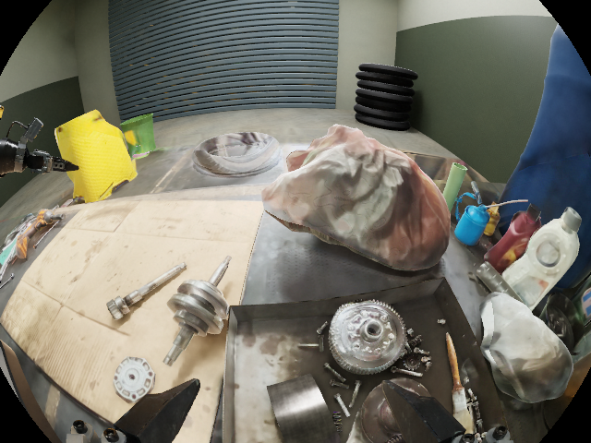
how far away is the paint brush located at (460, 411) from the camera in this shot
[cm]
17.6
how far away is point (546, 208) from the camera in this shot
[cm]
30.2
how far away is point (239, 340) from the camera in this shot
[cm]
30.6
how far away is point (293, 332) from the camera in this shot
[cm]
32.0
